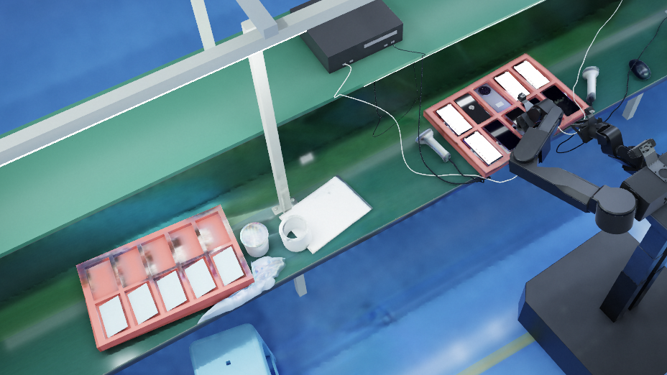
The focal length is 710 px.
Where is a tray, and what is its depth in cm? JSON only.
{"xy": [116, 272], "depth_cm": 263.0}
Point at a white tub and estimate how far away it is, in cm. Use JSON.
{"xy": [256, 238], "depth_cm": 265.2}
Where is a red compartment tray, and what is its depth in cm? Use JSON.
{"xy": [438, 122], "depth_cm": 298.4}
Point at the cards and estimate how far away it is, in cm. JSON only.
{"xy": [111, 324], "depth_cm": 252.0}
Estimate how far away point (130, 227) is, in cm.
283.2
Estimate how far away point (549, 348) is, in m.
3.095
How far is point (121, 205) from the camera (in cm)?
289.9
